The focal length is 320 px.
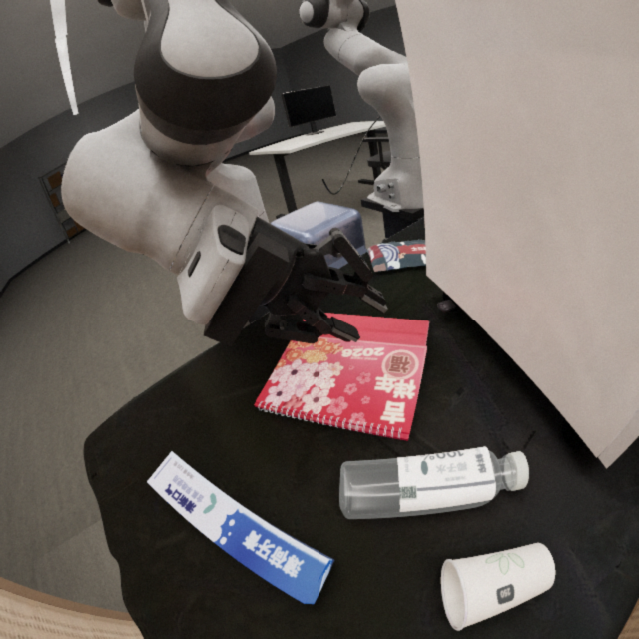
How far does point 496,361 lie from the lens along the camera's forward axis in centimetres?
39.5

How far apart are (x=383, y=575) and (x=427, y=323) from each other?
0.35 meters

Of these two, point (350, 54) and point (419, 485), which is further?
point (350, 54)

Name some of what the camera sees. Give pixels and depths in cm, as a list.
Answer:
- blue toothpaste box (177, 484): 30.6 cm
- clear bottle (442, 488): 24.2 cm
- red desk calendar (361, 391): 40.0 cm
- white paper cup (522, 578): 15.7 cm

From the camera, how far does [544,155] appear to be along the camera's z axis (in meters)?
0.20

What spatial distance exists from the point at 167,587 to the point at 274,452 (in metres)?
0.21

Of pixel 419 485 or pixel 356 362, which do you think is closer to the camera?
pixel 419 485

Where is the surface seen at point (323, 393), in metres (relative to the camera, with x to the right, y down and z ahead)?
(0.006, 0.096, 0.410)

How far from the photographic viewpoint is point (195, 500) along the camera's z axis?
28.8 centimetres

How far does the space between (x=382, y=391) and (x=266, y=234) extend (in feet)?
0.79

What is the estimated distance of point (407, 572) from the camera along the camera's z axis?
228 mm

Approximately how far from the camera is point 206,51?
0.450 feet

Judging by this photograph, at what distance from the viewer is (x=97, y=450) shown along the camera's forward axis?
0.40m

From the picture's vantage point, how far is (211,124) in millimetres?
172

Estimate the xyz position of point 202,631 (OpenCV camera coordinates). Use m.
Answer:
(-0.117, 0.311, 0.199)

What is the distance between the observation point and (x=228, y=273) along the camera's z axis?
8.23 inches

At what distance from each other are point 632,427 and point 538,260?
0.18 meters

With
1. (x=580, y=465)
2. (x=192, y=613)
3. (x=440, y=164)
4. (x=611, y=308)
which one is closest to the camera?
(x=611, y=308)
